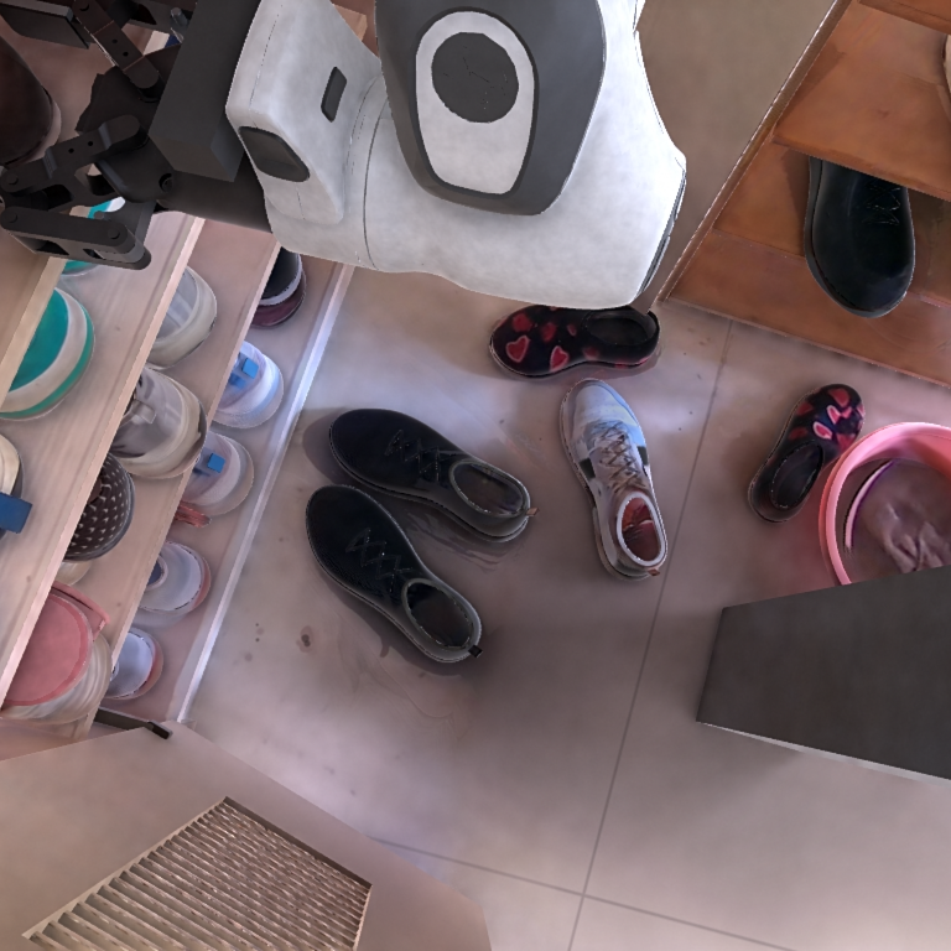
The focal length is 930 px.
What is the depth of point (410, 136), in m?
0.36
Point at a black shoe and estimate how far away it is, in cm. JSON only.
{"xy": [385, 447], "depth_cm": 105.1}
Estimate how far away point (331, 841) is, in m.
0.85
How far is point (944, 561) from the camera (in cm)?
117.0
